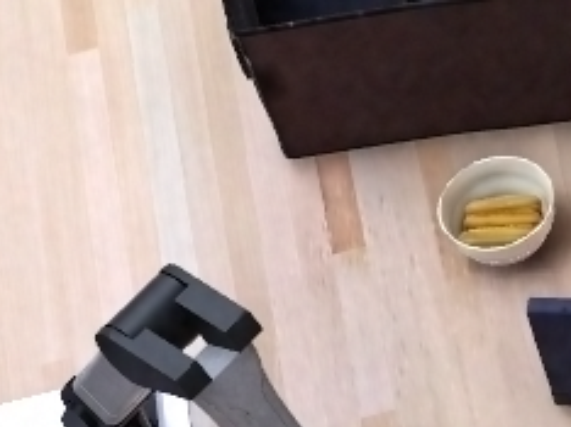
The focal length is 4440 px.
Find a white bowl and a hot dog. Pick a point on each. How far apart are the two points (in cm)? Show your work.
White bowl: at (503, 179), depth: about 421.3 cm
Hot dog: at (503, 208), depth: about 419.2 cm
Offset across the image: about 2.9 cm
Depth offset = 421.3 - 419.2 = 2.1 cm
Distance = sqrt(offset across the image^2 + depth offset^2) = sqrt(2.9^2 + 2.1^2) = 3.6 cm
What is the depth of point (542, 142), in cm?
425.4
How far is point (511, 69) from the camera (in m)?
4.197
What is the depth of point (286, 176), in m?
4.320
